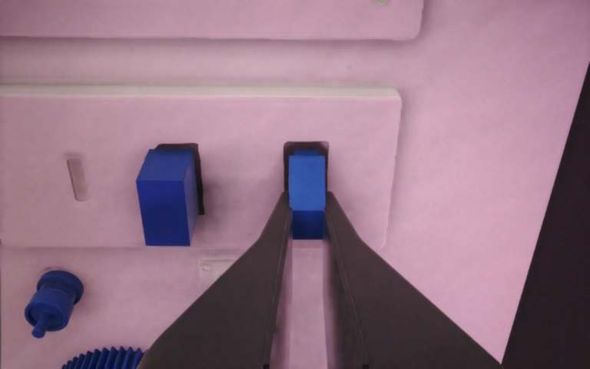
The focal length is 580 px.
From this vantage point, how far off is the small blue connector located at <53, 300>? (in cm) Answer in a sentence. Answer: The distance between the lens and the small blue connector located at <53, 300> is 18.0 centimeters.
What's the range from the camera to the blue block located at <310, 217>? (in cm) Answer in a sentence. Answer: Measured from the camera, the blue block located at <310, 217> is 14.6 centimeters away.
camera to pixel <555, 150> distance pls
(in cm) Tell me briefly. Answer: Measured from the camera, pixel <555, 150> is 16.8 centimeters away.
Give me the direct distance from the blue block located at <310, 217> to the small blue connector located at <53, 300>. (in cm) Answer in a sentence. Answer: Measured point to point, the blue block located at <310, 217> and the small blue connector located at <53, 300> are 9.1 centimeters apart.
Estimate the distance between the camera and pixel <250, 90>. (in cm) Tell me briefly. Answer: Looking through the camera, pixel <250, 90> is about 15.3 centimeters away.
